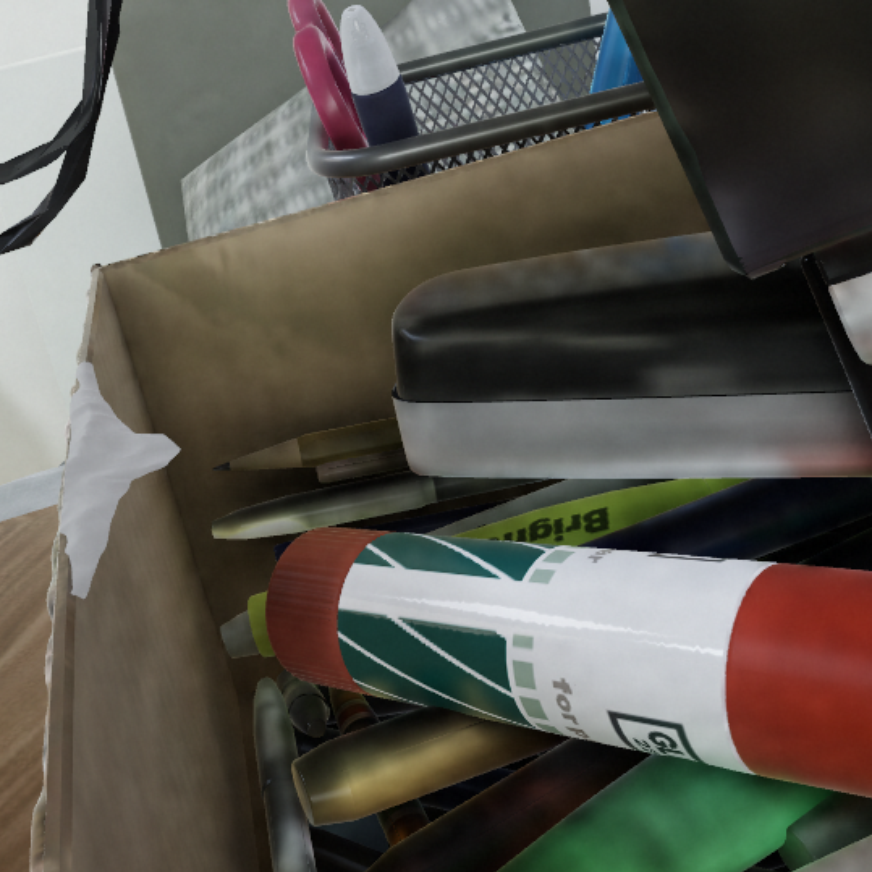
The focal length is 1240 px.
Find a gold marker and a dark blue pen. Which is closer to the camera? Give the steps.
Gold marker: at (368, 788), depth ≈ 17.7 cm
Dark blue pen: at (387, 112), depth ≈ 26.3 cm
Depths: 17.7 < 26.3
Closer to the camera: gold marker
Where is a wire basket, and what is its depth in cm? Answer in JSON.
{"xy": [445, 139], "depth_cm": 26.2}
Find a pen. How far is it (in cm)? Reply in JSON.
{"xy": [393, 491], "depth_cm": 24.4}
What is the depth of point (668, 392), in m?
0.161
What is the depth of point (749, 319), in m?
0.156
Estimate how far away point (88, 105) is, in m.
0.287
